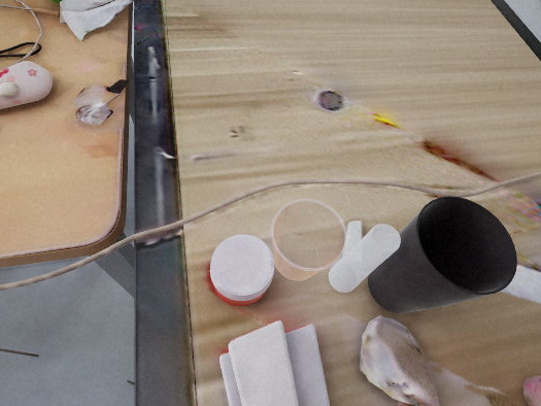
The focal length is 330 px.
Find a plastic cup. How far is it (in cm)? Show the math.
Pixel: (310, 223)
Edges: (288, 203), (322, 269)
Apparent span = √((322 − 288)² + (269 − 203)²) = 74 px
Physical span ≈ 7.6 cm
Distance = focal length × physical span ÷ apparent span = 330 × 7.6 ÷ 74 = 33.9 cm
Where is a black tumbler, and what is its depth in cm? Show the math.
Pixel: (481, 251)
Edges: (425, 205), (451, 304)
Apparent span = √((451 − 425)² + (304 − 205)²) = 102 px
Physical span ≈ 8.6 cm
Distance = focal length × physical span ÷ apparent span = 330 × 8.6 ÷ 102 = 27.8 cm
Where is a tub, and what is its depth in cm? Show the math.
Pixel: (248, 279)
Edges: (242, 234), (242, 306)
Apparent span = 306 − 234 = 72 px
Physical span ≈ 7.4 cm
Distance = focal length × physical span ÷ apparent span = 330 × 7.4 ÷ 72 = 33.9 cm
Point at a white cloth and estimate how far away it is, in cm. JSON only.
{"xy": [85, 21], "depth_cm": 54.9}
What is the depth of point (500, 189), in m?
0.489
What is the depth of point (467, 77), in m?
0.608
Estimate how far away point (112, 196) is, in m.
0.420
